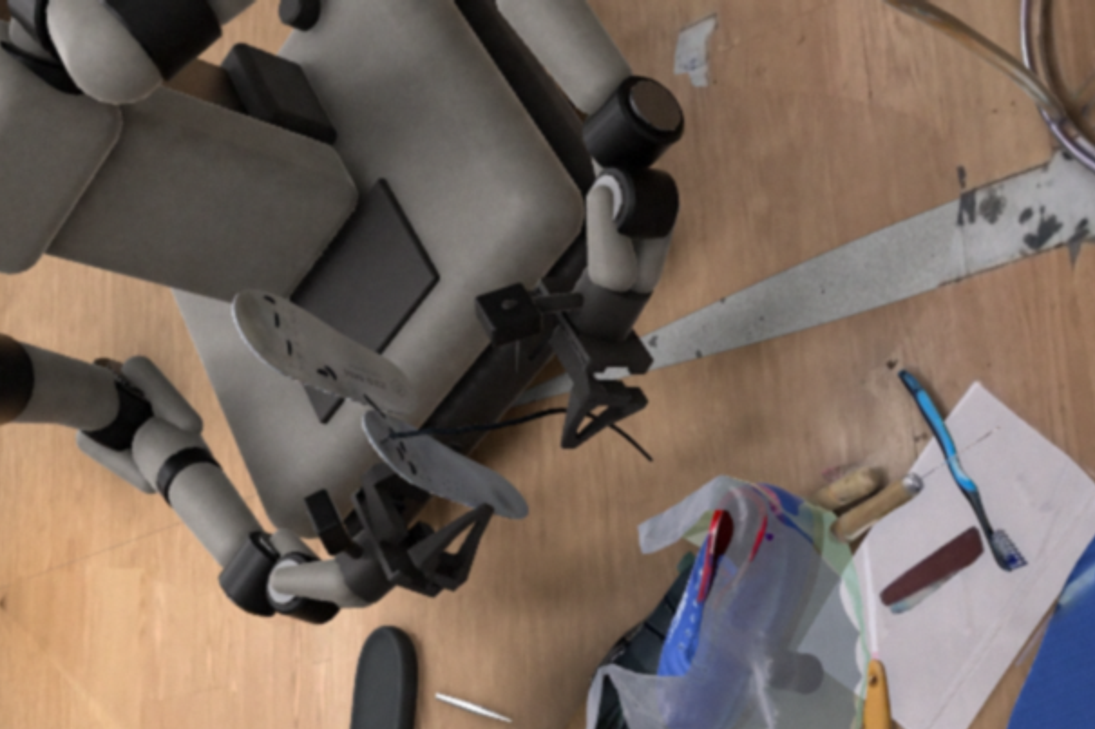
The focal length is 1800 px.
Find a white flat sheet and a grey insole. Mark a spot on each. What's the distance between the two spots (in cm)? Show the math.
White flat sheet: at (933, 666), depth ≈ 142.7 cm
Grey insole: at (304, 348), depth ≈ 146.7 cm
Offset in the image plane ≈ 56.1 cm
Depth offset = 146.7 − 142.7 = 4.0 cm
Distance = √(offset in the image plane² + depth offset²) = √(56.1² + 4.0²) = 56.2 cm
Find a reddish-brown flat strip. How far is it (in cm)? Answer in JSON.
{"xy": [936, 567], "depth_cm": 143.8}
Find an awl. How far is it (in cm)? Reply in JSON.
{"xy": [914, 483], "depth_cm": 145.1}
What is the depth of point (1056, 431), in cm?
138.9
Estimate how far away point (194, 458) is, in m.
1.764
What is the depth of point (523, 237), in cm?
161.8
